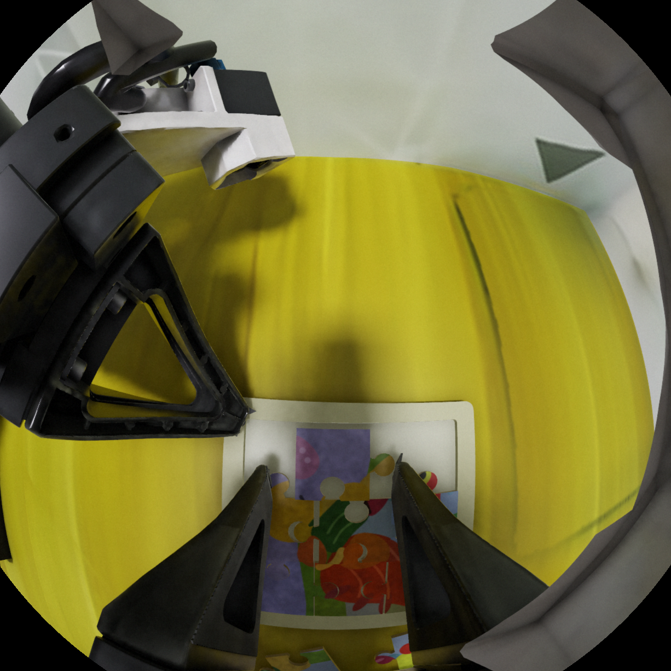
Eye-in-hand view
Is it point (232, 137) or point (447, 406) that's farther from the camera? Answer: point (447, 406)
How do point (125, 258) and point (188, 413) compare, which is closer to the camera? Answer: point (125, 258)
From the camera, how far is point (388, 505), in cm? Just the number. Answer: 9.8
